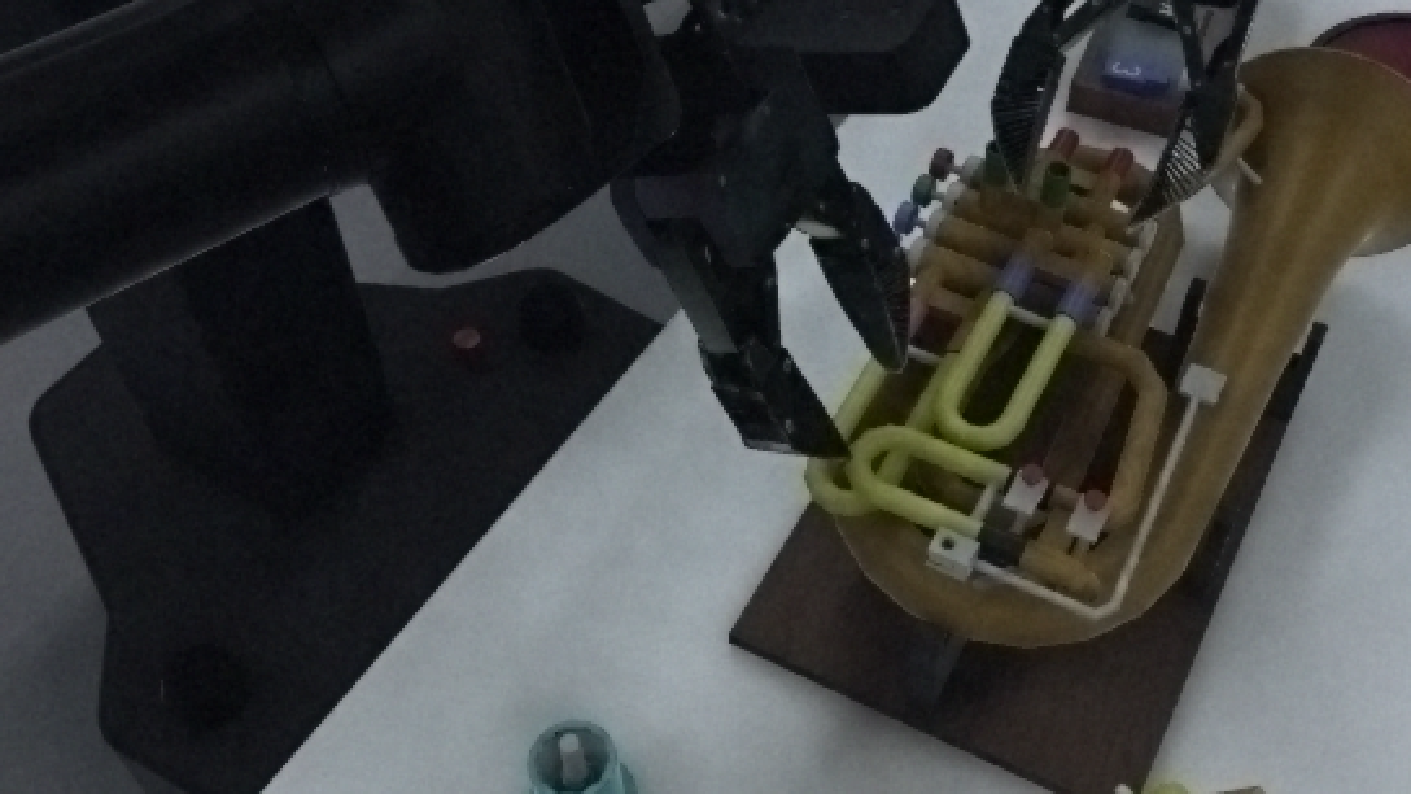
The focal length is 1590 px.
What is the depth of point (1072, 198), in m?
0.886
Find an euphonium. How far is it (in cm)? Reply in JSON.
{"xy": [1344, 128], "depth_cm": 92.5}
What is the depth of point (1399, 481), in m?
0.938
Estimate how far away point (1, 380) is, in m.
1.898
